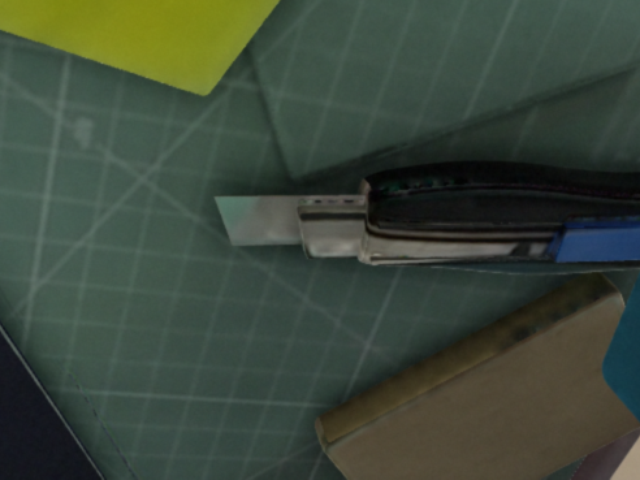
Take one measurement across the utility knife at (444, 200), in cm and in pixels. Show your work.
Actual size ≈ 2.9 cm
Edges: (441, 267), (446, 161)
Size in pixels = √((446 - 441)² + (267 - 161)²) = 106 px
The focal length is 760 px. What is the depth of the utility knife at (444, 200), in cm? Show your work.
Distance = focal length · actual size / size in pixels = 760 · 2.9 / 106 = 20.8 cm
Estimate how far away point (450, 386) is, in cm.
23.6
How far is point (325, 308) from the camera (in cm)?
22.7
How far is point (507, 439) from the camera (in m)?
0.26
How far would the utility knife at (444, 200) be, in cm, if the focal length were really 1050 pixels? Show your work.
Distance = focal length · actual size / size in pixels = 1050 · 2.9 / 106 = 28.7 cm
